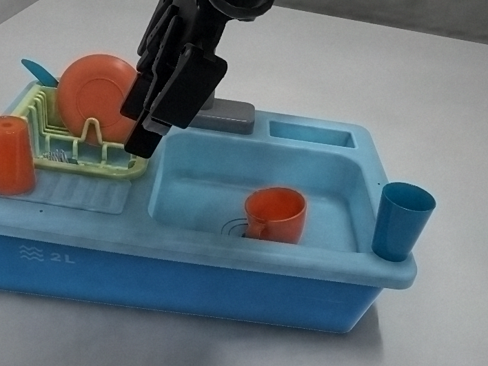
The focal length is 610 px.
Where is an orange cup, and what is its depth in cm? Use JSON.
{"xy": [15, 145], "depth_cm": 46.8}
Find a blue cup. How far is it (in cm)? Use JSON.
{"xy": [404, 216], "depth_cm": 45.3}
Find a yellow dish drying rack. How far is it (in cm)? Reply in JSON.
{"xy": [49, 114], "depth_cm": 66.4}
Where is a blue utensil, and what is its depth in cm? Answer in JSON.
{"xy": [43, 73], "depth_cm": 65.2}
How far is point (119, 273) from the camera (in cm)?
50.8
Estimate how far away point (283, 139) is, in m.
0.64
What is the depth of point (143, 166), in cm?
54.0
